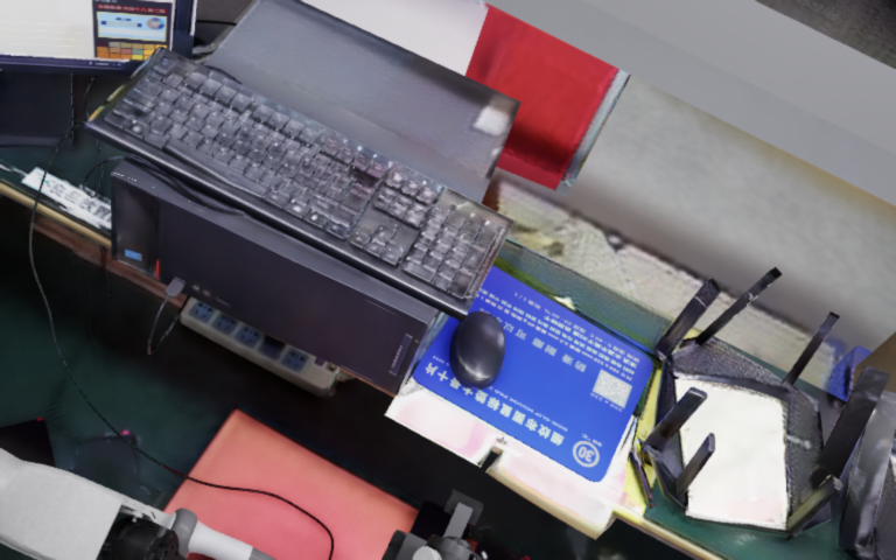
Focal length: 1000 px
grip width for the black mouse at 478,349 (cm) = 6.7
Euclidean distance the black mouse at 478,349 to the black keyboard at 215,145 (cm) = 38.7
